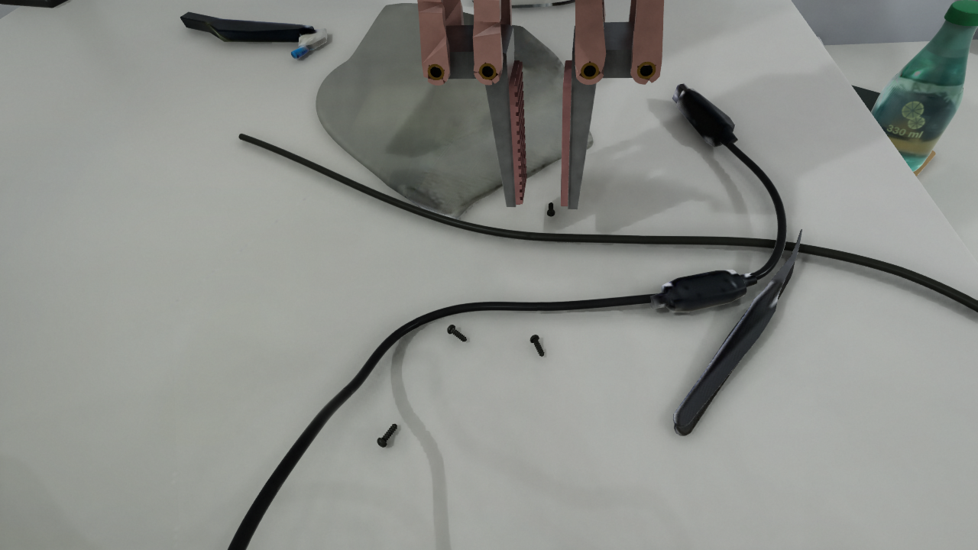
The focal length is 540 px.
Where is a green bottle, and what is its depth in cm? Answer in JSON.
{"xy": [911, 104], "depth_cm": 51.7}
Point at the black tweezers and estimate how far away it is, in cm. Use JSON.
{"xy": [701, 393], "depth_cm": 19.3}
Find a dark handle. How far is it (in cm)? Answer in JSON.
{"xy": [276, 31], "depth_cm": 41.7}
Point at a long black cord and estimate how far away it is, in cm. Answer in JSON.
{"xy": [470, 226], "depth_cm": 26.1}
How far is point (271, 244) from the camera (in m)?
0.27
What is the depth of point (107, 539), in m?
0.18
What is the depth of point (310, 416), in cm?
20.3
